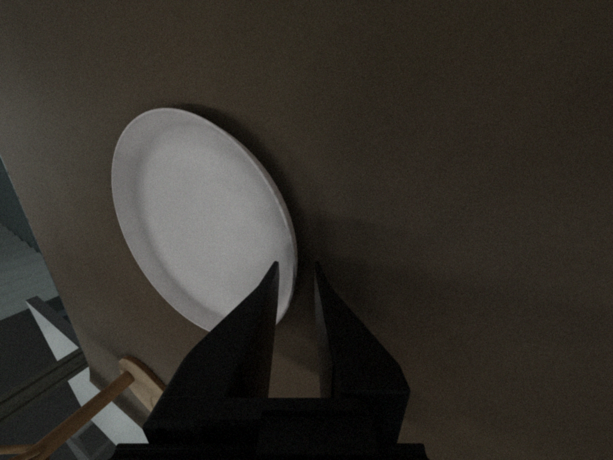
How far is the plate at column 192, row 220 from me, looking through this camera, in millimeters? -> roughly 174 millimeters
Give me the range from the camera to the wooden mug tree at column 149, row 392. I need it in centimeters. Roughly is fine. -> roughly 36 centimeters
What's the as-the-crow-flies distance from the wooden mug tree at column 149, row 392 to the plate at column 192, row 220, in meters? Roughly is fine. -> roughly 0.39 meters
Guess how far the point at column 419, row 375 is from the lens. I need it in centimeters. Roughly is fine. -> roughly 14 centimeters
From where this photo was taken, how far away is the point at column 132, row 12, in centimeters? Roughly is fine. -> roughly 13 centimeters
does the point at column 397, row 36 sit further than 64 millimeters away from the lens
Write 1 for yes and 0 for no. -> 1
